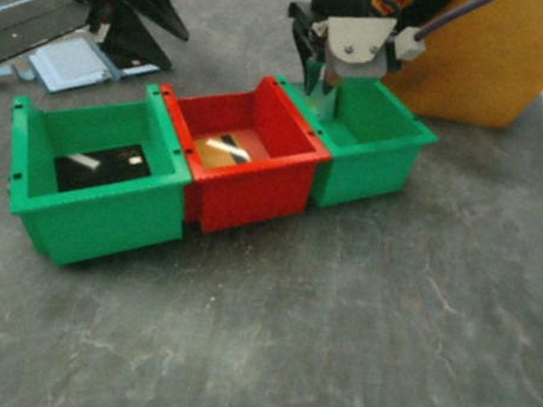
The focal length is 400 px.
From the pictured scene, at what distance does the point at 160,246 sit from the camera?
35.7cm

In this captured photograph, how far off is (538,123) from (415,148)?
12.99 inches

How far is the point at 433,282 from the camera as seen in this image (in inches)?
14.41

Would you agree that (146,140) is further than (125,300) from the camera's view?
Yes

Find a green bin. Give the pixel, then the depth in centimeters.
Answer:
(378, 134), 45.6 centimeters

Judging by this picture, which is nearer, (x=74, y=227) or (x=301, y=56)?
(x=74, y=227)

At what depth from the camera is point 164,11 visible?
44.8cm

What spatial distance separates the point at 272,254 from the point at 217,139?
6.60 inches

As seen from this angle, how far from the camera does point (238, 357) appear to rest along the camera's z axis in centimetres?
29.9

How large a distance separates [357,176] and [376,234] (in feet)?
0.201

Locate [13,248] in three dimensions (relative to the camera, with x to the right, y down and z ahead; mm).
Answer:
(-212, 37, 338)

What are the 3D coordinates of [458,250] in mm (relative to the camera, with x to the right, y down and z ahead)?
(187, 46, 397)

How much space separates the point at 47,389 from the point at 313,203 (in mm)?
268

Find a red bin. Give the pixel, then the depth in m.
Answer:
[281,178], 0.353 m

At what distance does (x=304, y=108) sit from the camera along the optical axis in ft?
1.292

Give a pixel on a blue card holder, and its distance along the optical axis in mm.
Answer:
[61, 56], 523 mm

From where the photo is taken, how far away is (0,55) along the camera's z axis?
1.739 feet

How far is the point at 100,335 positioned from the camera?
298mm

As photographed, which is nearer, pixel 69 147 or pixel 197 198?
pixel 197 198

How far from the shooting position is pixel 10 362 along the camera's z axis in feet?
0.914
